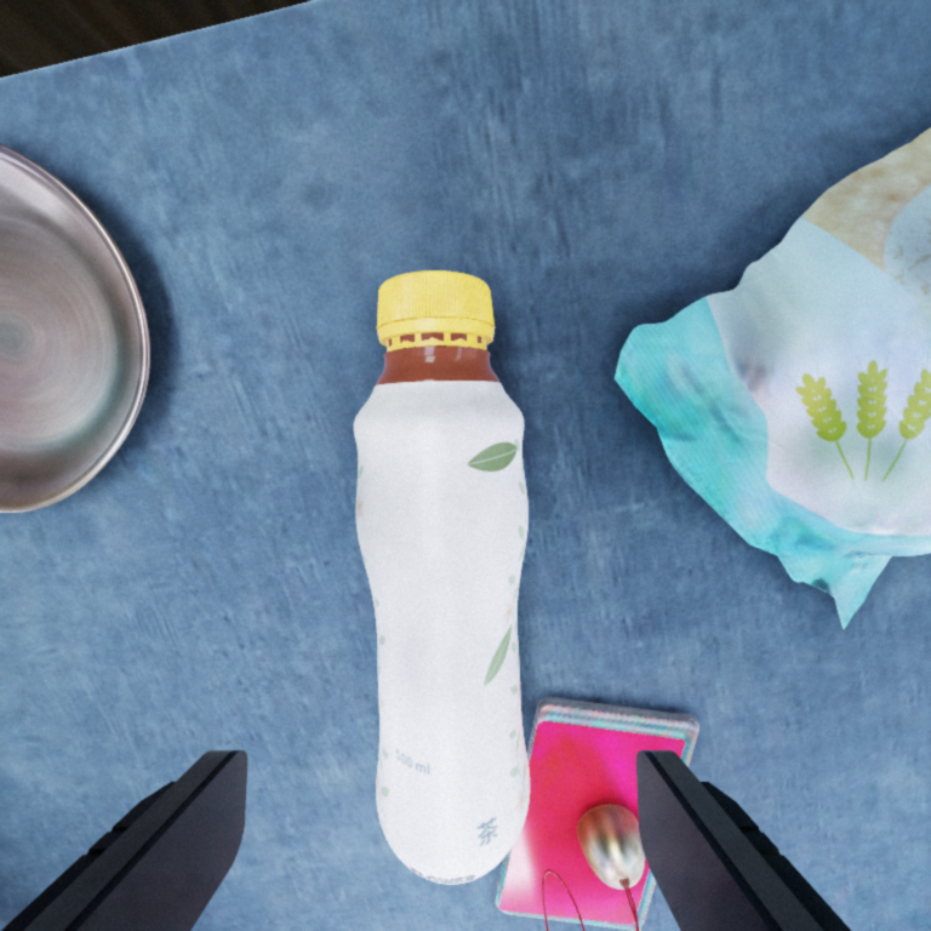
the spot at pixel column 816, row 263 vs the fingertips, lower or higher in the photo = higher
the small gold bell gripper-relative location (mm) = 71 to the right, 95 down and 91 forward
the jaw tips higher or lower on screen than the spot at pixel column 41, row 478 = lower
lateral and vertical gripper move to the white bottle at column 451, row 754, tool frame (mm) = 1 to the right and 19 down
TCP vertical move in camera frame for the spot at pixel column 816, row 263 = up
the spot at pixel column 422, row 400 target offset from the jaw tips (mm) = 7 to the left, 92 up and 10 forward
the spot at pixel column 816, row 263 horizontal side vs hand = right
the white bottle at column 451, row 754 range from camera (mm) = 119
